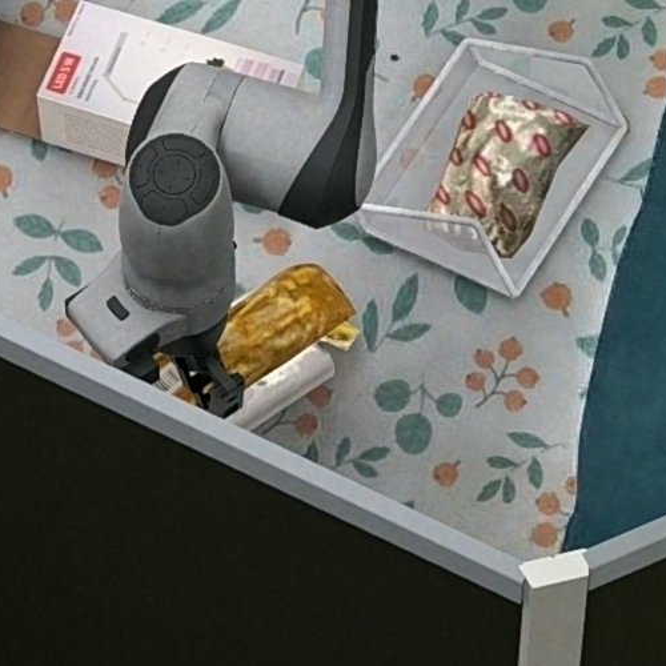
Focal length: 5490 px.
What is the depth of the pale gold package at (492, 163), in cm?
471.3
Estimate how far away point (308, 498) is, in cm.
336.0
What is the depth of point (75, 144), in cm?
460.3
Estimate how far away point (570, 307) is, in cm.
456.5
